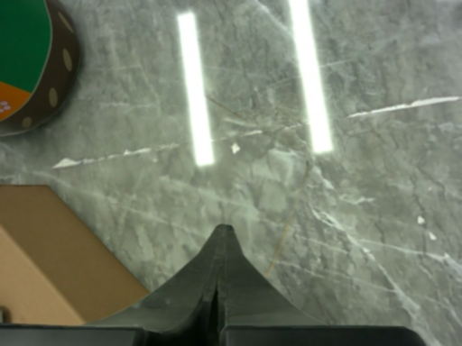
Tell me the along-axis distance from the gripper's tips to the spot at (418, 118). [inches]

Around 2.7 inches

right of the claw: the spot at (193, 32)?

No

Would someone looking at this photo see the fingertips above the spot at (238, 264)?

Yes

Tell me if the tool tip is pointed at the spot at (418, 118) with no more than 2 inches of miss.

No

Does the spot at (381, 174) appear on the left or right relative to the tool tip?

Right

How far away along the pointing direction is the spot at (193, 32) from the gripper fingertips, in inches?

Around 5.7 inches

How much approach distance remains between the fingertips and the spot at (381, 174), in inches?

Around 1.8 inches

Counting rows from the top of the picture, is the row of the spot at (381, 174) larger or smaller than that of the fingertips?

Smaller

